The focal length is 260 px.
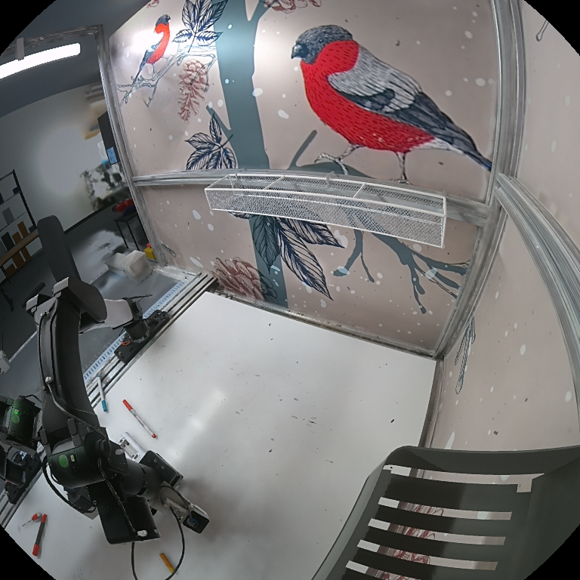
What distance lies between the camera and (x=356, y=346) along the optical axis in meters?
0.58

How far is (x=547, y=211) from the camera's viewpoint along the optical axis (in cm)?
16.3

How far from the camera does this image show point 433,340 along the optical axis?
0.57 meters

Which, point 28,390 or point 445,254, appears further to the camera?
point 28,390

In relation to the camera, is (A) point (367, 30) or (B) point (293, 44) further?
(B) point (293, 44)

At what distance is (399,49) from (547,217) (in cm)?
33.0

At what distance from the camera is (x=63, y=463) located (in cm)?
14.6

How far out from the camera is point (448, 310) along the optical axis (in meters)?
0.50

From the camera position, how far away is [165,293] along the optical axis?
0.83 meters

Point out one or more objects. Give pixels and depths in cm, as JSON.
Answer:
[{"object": "white wire mesh hanging basket", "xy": [268, 191], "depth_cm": 40.7}, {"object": "white tub", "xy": [140, 269], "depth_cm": 89.2}, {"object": "dark grey hanging basket", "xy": [461, 458], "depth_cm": 7.8}]

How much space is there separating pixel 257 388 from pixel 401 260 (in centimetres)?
40.8

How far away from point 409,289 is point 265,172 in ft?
1.30

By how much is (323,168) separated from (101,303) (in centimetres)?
47.7

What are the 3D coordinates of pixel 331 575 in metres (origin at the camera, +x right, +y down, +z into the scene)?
(0.022, 0.155, 0.075)

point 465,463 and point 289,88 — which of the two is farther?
point 289,88

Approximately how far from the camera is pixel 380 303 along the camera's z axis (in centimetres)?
59.5

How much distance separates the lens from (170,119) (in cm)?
53.4

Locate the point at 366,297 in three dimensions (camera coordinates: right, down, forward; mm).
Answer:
(186, 19, 605)
